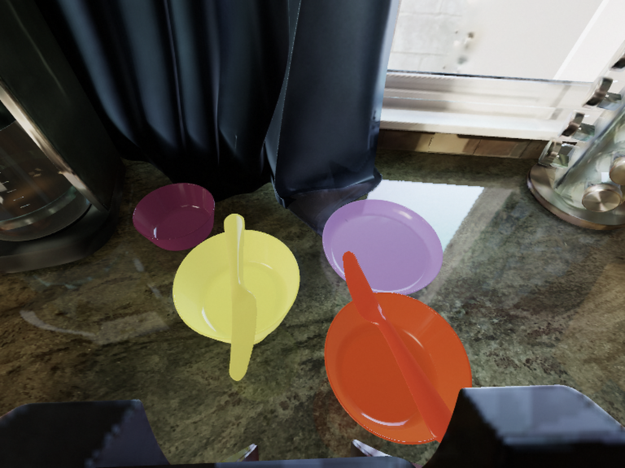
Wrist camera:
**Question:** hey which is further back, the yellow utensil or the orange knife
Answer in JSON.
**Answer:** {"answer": "yellow utensil"}

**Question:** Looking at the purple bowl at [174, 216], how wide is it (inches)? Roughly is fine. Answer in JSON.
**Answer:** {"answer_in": 5}

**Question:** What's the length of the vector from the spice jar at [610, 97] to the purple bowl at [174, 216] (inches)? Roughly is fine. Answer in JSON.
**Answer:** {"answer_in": 28}

